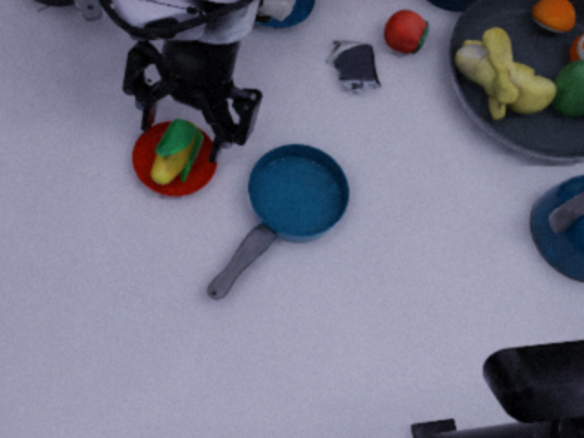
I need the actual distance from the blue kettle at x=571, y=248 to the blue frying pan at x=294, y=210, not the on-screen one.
30.4 cm

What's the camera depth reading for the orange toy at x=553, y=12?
96.3 cm

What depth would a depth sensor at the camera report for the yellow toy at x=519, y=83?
91.2 cm

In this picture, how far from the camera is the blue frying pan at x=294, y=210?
86.5 cm

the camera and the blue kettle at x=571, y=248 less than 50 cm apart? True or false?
False

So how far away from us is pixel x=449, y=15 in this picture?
100.4 cm

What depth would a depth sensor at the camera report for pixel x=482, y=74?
92.1 cm

